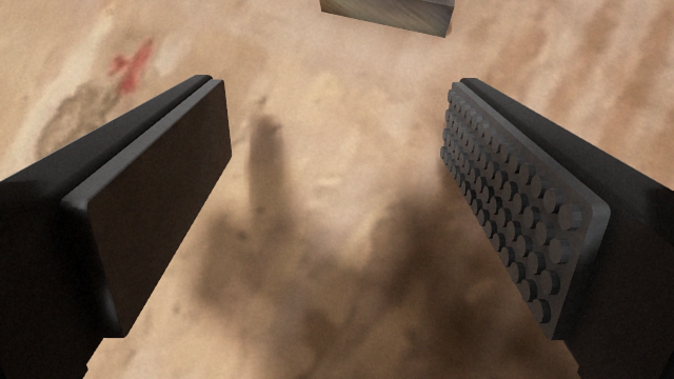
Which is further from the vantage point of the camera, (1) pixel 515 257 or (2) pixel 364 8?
(2) pixel 364 8

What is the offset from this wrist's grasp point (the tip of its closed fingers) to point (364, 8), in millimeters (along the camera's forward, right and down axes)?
(30, 10, -41)

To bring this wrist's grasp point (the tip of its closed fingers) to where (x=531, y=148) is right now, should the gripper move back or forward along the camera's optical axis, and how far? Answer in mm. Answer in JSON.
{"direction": "back", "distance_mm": 48}

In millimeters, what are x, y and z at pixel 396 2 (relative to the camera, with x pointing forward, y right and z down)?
(132, 19, -59)

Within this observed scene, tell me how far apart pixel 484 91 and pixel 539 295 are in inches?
1.87

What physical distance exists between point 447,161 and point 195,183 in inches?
2.29

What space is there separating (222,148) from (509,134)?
64 mm

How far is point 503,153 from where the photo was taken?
0.067 m

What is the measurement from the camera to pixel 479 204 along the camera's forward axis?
8.0cm

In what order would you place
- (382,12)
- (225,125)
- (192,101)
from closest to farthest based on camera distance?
(192,101), (225,125), (382,12)

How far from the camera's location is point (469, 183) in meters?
0.087

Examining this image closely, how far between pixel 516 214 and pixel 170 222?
5.5 cm

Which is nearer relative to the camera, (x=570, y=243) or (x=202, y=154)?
(x=570, y=243)

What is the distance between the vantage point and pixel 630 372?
0.043 meters

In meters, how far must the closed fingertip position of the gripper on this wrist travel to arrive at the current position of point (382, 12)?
0.051

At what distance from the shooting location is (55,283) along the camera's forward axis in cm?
4.5

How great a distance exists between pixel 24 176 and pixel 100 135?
1.4cm

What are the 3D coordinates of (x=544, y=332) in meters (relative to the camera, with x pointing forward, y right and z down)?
(0.056, 0.028, 0.019)

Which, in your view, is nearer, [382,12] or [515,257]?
[515,257]

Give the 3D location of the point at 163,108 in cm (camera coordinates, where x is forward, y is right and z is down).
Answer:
(7.5, -3.1, -1.4)

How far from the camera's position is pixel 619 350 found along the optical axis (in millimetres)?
44

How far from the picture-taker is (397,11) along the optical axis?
13.6 cm

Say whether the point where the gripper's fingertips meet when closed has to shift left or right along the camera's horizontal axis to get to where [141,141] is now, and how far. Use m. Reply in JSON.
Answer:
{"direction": "left", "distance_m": 0.029}

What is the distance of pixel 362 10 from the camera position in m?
0.140

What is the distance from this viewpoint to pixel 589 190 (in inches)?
1.94

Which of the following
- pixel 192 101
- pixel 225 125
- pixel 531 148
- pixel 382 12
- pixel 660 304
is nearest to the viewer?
pixel 660 304

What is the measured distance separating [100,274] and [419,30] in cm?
12.6
